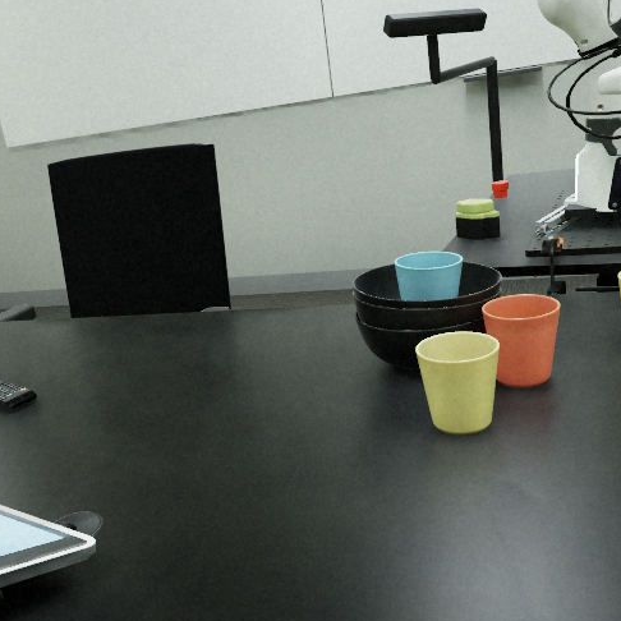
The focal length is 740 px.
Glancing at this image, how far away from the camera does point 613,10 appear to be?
2.874ft

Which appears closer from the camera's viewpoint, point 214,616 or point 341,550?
point 214,616

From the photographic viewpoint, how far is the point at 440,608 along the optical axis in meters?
0.502

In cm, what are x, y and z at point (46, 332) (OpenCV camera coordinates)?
(-45.5, 3.8, 124.4)

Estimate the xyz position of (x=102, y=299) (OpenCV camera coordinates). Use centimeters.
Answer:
(-48.6, -2.6, 170.3)

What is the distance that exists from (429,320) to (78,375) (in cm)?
51.1

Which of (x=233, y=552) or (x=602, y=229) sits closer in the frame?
(x=233, y=552)

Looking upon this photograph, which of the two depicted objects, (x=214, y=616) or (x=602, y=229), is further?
(x=602, y=229)

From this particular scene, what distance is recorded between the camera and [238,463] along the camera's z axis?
72.8cm

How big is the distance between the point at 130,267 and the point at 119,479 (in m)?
0.999

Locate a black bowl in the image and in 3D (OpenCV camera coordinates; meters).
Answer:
[385, 286], at (0.094, -0.029, 0.958)

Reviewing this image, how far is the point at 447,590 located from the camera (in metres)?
0.518

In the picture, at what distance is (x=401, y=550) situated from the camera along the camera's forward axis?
0.567m

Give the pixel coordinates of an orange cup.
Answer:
(534, 322)

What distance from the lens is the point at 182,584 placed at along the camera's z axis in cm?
55.8

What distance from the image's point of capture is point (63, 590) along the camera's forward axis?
567mm

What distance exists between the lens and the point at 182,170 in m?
1.535

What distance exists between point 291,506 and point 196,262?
38.84 inches

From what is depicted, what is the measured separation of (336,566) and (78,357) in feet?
2.202
